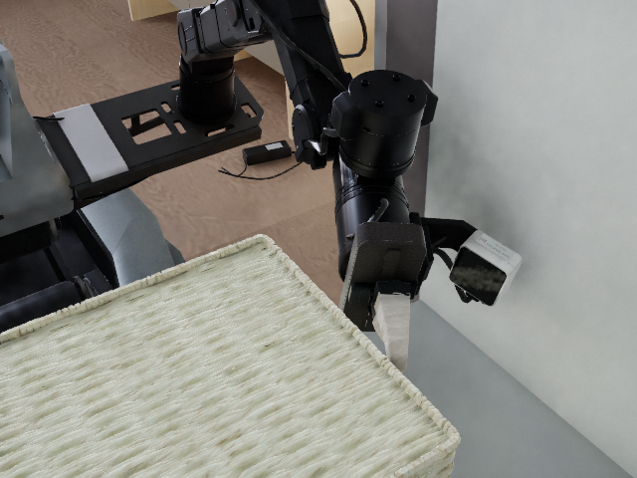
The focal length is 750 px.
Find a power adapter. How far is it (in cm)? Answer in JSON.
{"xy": [263, 150], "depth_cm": 197.8}
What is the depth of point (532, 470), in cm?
57.5
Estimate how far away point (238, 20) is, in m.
0.743
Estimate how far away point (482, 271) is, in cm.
55.8
